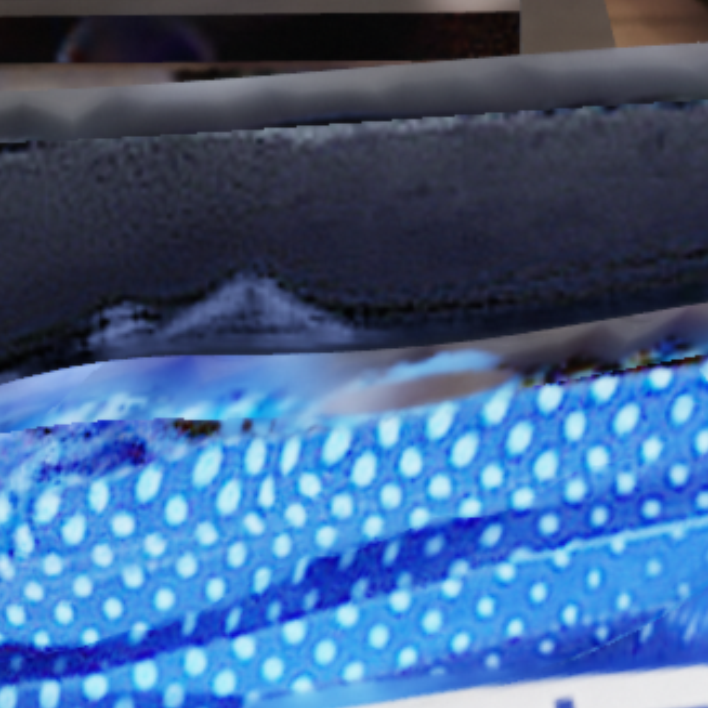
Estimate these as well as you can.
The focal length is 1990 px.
Can you tell how far the spot at (224, 408) is from the camera? Reply in plain English.
Answer: 13.3 in or so.
distance camera the spot at (341, 464)
Reply in plain English.
Answer: About 12.9 in from the camera.
Give me the range from the camera to the spot at (410, 271). Reply in plain English.
Answer: The camera is 14.5 in from the spot at (410, 271).
how far between the spot at (7, 700) and the spot at (410, 271)
Reply in plain English.
Answer: Somewhere around 4.2 in.
How far is the spot at (652, 579) from me, looking through this camera? Reply in plain English.
Answer: Around 12.6 in.
Depth estimate for the spot at (7, 700), please. Reply in plain English.
Answer: 13.4 in.
